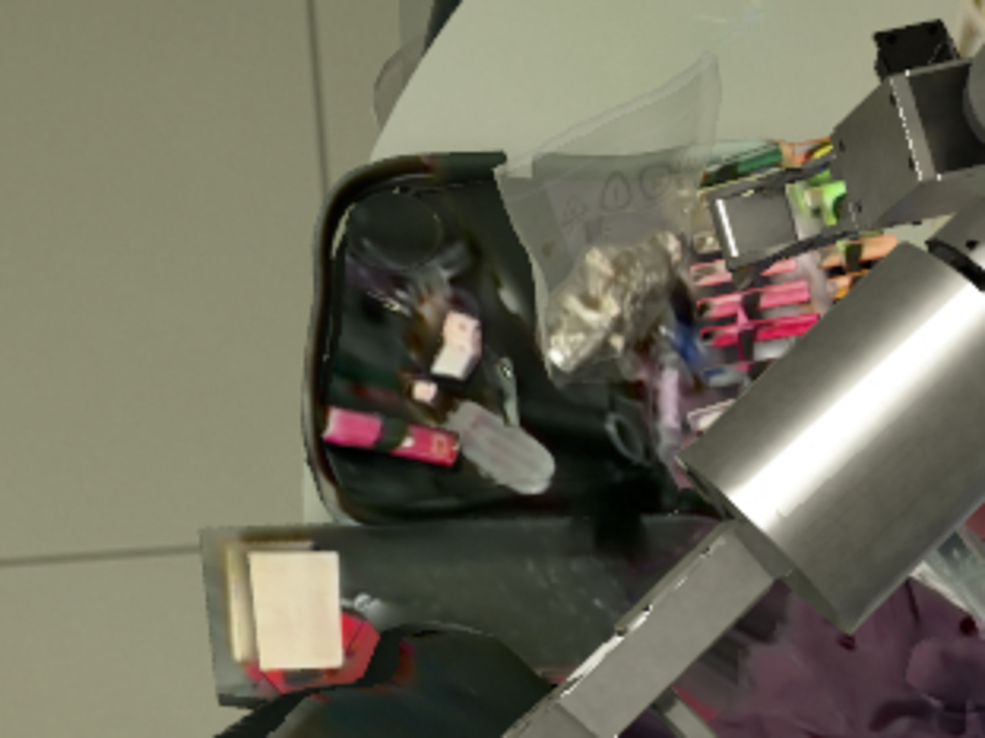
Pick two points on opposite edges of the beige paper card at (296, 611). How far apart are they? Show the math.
True size: about 4.3 cm
Opposite edges: (254, 611), (342, 611)
Apparent size = 342 - 254 = 88 px
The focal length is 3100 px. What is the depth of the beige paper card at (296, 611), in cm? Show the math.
Distance = focal length * true size / apparent size = 3100 * 4.3 / 88 = 151.5 cm
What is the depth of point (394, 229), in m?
1.667
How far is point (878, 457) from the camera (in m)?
0.889
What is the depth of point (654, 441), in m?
1.574
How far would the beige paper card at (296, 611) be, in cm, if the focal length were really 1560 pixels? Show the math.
Distance = focal length * true size / apparent size = 1560 * 4.3 / 88 = 76.2 cm
